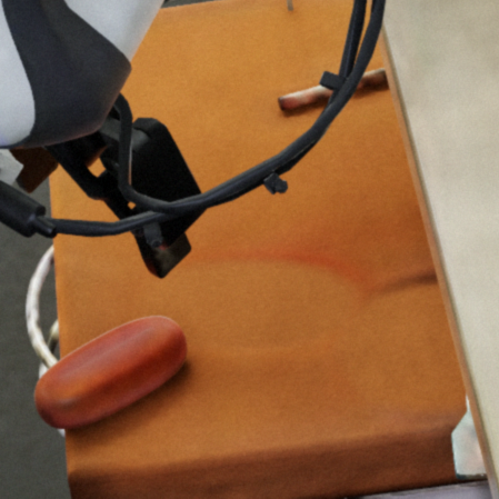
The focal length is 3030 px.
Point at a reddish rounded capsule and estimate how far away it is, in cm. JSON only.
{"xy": [129, 358], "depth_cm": 149.6}
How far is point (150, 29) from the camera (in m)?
1.766
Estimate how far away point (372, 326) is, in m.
1.516
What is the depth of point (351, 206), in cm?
159.7
